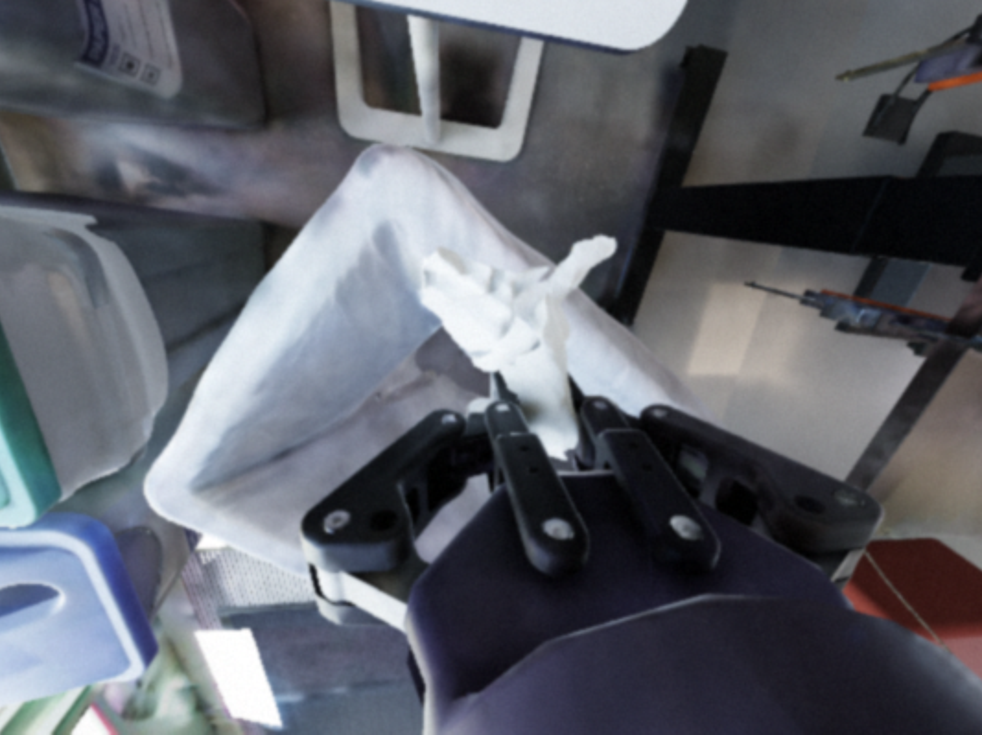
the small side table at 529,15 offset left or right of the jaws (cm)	right 2.5
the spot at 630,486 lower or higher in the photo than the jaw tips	lower
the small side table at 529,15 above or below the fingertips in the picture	above
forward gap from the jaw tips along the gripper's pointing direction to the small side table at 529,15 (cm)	19.2
